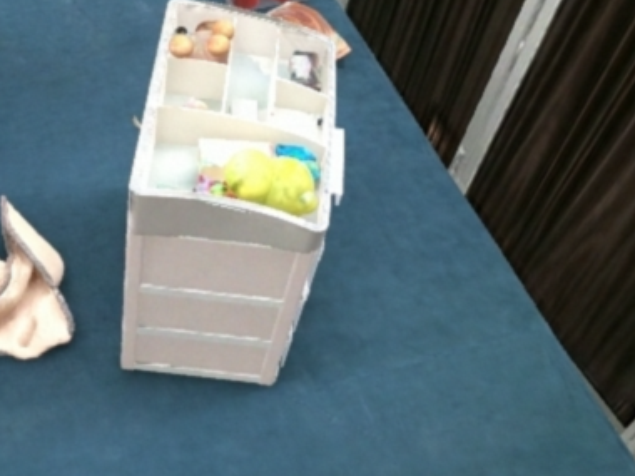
est. distance pixel (463,369) to the yellow round toy near (293,189): 31 cm
the peach toy near (216,49) depth estimate: 67 cm
estimated depth of the yellow round toy near (293,189): 60 cm
foreground pick, pixel (184,149) vs pixel (463,369): Pixel (184,149)
sensor-to-white drawer organizer near (229,313) distance: 70 cm
shallower of pixel (112,319) and pixel (279,204): Pixel (279,204)
camera depth of pixel (465,314): 87 cm
range to pixel (386,181): 96 cm
